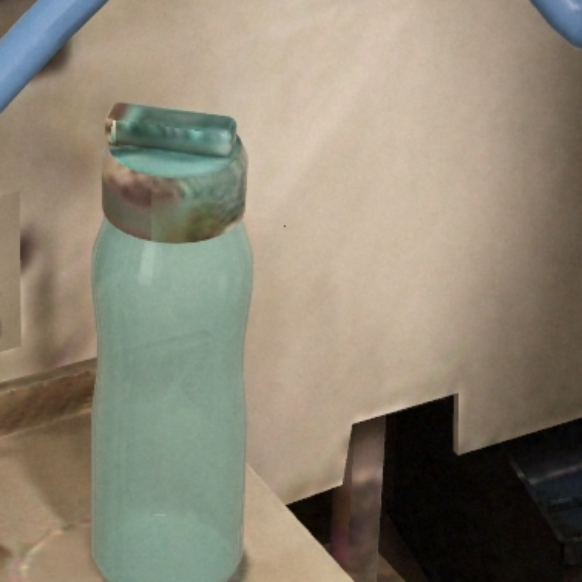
**Check if the teal water bottle located at x=159, y=368 is closer to camera than the blue air hose located at x=34, y=28.**
no

**i need the depth for the spot at x=504, y=499**
approximately 185cm

**Where along the depth axis is the spot at x=524, y=565, counting from the camera?**
approximately 184cm

**Depth estimate for the spot at x=8, y=226, please.**
approximately 150cm

**Distance of the spot at x=11, y=297 from the lens?**
approximately 152cm

**Could you estimate how far the spot at x=507, y=448 is from the camera?**
approximately 183cm

**Say the depth of the spot at x=480, y=544.**
approximately 191cm

